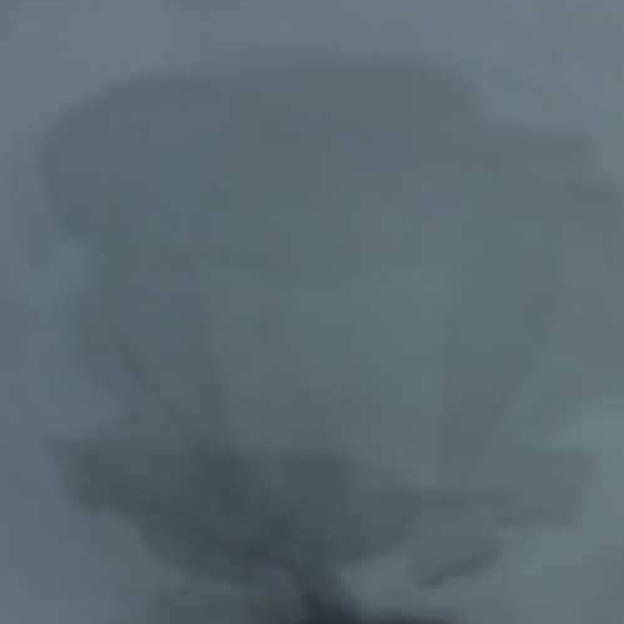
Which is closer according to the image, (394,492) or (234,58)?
(234,58)

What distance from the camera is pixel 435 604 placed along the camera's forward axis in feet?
0.416

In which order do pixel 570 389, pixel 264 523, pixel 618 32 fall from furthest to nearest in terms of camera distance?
pixel 264 523 > pixel 570 389 > pixel 618 32

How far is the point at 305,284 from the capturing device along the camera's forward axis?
0.340ft

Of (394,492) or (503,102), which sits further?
(394,492)

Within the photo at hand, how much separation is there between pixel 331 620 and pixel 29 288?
13.3cm

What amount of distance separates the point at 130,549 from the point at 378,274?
11.4cm

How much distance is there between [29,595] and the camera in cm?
15.1

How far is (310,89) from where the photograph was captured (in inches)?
3.64

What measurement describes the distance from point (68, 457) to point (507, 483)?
0.123 meters

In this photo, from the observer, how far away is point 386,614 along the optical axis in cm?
13.0

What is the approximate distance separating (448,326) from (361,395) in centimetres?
2.5

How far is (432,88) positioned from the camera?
89 millimetres

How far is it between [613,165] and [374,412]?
79mm

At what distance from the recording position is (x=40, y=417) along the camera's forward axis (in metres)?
0.123

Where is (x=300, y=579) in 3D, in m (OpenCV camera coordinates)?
(-0.005, 0.079, 0.128)

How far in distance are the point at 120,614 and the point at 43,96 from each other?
0.556 ft

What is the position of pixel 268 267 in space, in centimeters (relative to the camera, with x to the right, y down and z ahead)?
(-0.9, -1.0, 10.4)

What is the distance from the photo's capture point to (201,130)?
9.7cm

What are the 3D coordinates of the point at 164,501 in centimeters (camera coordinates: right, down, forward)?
(-4.3, 5.2, 12.5)

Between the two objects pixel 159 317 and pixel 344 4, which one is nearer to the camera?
pixel 344 4

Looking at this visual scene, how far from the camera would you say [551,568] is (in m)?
0.119

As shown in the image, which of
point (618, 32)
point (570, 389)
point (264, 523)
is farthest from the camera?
point (264, 523)
